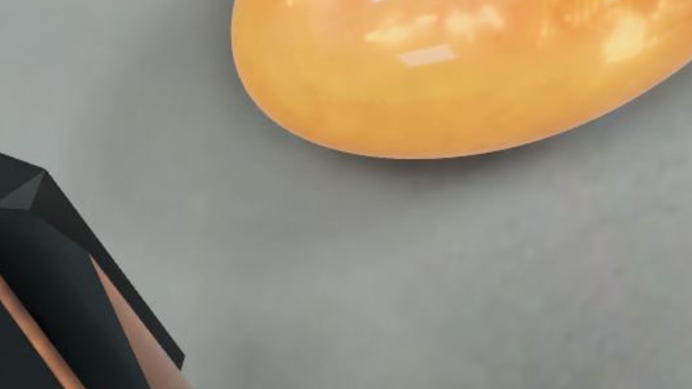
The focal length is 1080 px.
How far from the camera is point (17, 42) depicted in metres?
0.187

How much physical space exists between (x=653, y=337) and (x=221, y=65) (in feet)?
0.318

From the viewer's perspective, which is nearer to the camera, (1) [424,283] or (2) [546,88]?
(2) [546,88]

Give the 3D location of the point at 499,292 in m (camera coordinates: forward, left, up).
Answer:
(0.202, -0.029, -0.018)

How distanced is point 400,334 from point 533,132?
0.050 metres

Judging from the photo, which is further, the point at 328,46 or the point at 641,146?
the point at 641,146

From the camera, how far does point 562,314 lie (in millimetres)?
204

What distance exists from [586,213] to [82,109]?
0.095 meters

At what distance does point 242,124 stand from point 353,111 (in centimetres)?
4.2

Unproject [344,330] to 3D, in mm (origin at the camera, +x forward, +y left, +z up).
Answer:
(195, 0, -25)

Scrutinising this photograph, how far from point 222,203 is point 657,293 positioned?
8.6cm

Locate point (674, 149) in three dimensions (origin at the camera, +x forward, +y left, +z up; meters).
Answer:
(0.213, -0.065, 0.009)

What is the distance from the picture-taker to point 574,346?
20.4cm

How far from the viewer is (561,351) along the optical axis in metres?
0.204

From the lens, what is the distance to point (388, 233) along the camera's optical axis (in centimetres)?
19.9

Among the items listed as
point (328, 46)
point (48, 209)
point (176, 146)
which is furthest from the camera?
point (176, 146)

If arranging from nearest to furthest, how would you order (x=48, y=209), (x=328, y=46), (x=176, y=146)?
1. (x=48, y=209)
2. (x=328, y=46)
3. (x=176, y=146)

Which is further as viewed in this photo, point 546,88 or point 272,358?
point 272,358

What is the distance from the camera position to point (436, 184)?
7.93 inches

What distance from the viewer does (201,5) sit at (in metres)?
0.195

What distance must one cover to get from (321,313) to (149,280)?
31mm

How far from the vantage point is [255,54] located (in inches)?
6.26

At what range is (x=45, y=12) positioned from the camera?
189 mm
